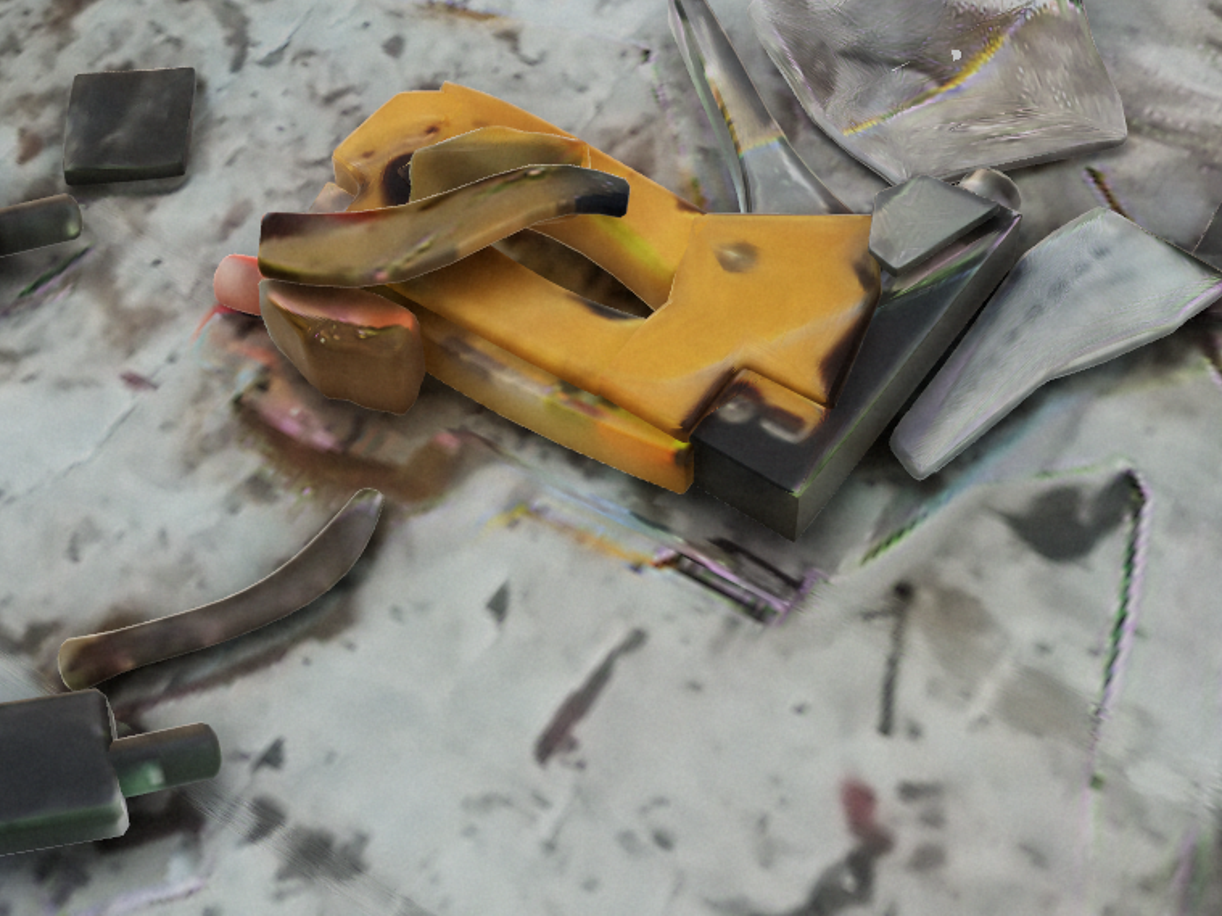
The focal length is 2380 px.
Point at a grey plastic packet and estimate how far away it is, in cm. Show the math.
Pixel: (1015, 97)
Edges: (780, 73), (1112, 81)
Apparent span = √((1112 − 780)² + (81 − 73)²) = 332 px
Real span ≈ 9.5 cm
Depth = focal length × real span ÷ apparent span = 2380 × 9.5 ÷ 332 = 68.1 cm
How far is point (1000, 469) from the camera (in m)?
0.62
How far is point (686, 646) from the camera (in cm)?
59.9
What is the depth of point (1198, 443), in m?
0.62
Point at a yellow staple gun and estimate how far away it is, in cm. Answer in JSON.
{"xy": [836, 353], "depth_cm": 61.7}
